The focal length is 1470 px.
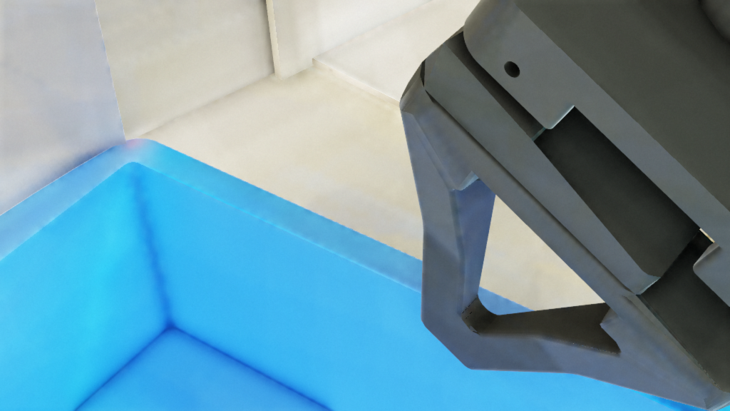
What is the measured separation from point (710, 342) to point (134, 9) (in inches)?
10.98

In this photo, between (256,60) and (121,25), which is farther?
(256,60)

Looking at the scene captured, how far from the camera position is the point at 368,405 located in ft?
1.187

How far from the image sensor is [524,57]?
7.61 inches

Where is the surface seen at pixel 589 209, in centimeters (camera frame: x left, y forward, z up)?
(-3.2, 20.5, -0.1)

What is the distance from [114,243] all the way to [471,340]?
0.132 meters

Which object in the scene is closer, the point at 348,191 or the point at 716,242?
the point at 716,242

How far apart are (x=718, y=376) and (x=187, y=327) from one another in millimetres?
210

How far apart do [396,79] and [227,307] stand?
134mm

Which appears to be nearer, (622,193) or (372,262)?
(622,193)

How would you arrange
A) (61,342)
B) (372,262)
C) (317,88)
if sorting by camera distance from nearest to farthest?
(372,262)
(61,342)
(317,88)

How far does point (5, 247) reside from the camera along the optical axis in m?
0.345

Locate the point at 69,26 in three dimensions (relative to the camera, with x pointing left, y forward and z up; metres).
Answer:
(0.070, 0.347, 0.042)

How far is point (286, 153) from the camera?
465mm

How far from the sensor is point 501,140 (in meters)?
0.209

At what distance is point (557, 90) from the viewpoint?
19.3cm

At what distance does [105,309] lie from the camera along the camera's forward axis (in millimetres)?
378

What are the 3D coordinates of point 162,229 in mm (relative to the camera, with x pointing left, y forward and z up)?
(52, 377, -6)

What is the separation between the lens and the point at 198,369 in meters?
0.388

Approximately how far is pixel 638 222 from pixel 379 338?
0.463 ft

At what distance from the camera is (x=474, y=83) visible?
0.206m

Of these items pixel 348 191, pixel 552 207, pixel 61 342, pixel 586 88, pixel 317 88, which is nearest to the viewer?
pixel 586 88

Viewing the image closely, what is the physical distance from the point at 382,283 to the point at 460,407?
0.035m
